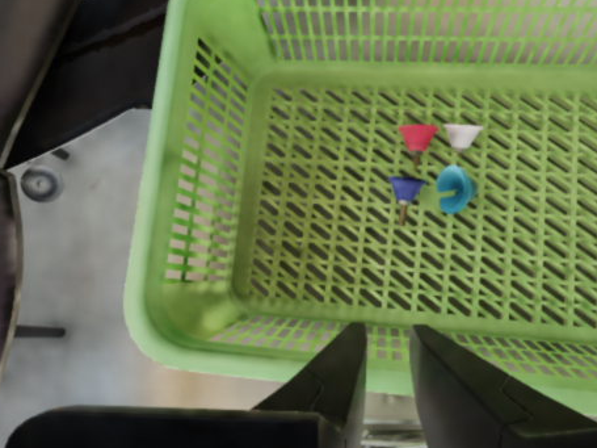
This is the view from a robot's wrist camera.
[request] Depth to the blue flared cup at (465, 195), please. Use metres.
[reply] around 0.195m
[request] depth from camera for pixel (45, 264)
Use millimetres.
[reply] around 268mm
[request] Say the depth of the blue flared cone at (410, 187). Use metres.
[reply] around 0.208m
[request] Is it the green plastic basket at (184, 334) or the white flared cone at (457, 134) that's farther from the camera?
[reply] the white flared cone
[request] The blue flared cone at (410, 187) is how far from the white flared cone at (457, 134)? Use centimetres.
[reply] around 4.0cm
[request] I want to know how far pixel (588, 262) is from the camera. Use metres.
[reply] around 0.192m
